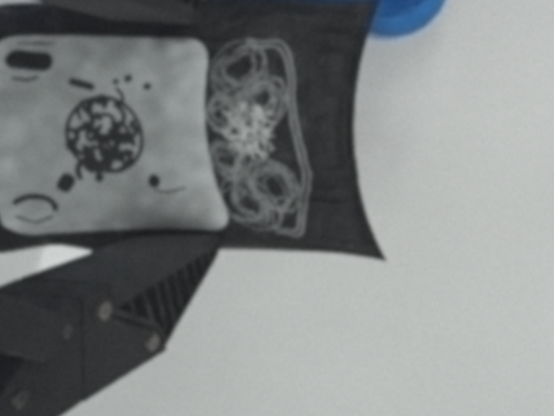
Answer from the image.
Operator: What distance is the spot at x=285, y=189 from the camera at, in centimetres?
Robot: Approximately 17.1 cm
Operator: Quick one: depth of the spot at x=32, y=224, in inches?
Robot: Approximately 6.9 in
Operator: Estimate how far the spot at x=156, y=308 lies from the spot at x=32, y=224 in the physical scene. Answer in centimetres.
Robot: Approximately 5.0 cm
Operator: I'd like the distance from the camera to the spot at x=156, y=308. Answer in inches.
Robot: Approximately 6.0 in
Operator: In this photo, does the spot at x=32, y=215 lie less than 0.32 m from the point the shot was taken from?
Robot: Yep
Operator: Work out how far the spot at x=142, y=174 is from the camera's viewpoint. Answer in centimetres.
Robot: Approximately 16.8 cm
